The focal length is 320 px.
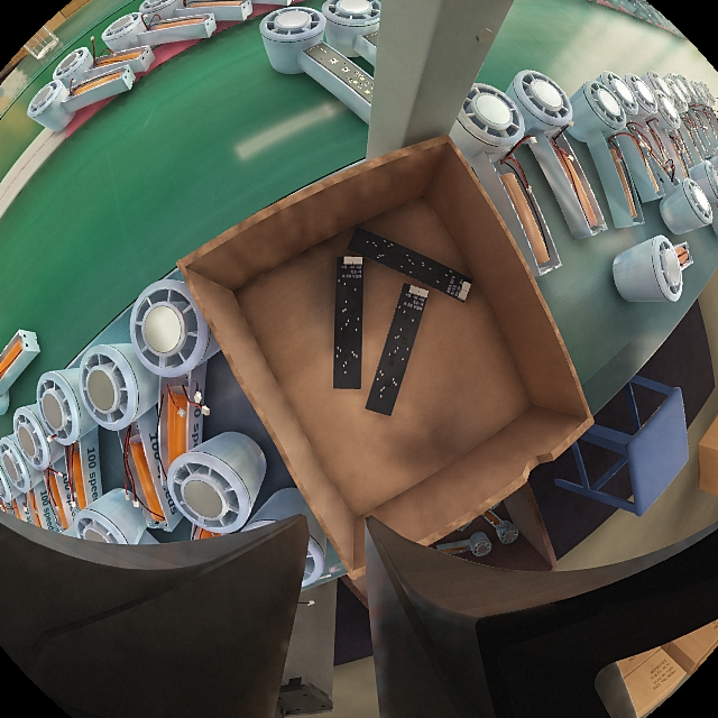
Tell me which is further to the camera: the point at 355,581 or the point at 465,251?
the point at 355,581

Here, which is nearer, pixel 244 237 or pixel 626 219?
pixel 244 237

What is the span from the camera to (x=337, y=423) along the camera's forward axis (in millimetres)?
224

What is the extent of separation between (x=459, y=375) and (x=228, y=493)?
0.581 ft

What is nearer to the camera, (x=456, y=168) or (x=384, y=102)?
(x=384, y=102)

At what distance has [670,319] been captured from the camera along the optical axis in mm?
235

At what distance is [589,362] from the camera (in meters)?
0.232

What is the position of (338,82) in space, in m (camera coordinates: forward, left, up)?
(0.193, 0.017, 0.230)

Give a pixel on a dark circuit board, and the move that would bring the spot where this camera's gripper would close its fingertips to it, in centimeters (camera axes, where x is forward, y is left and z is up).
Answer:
(397, 367), offset (13.1, -3.4, 4.7)

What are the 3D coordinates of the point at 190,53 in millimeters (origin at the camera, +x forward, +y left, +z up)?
(211, 202, 366)

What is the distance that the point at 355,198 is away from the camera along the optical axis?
175 millimetres

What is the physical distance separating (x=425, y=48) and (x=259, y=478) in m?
0.252

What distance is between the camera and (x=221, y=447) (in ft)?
0.598

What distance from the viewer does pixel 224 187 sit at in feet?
0.727

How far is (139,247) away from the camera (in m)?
0.220

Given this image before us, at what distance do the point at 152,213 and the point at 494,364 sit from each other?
31.7 cm

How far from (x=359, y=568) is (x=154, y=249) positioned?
0.941 feet

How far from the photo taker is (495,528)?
2.586ft
